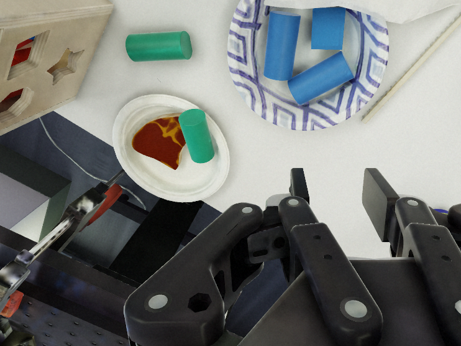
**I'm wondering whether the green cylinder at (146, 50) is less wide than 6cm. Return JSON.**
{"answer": true}

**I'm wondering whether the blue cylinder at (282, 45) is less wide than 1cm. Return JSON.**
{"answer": false}

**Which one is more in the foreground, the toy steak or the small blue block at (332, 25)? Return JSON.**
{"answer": "small blue block"}

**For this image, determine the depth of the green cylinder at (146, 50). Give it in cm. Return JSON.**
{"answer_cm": 31.1}

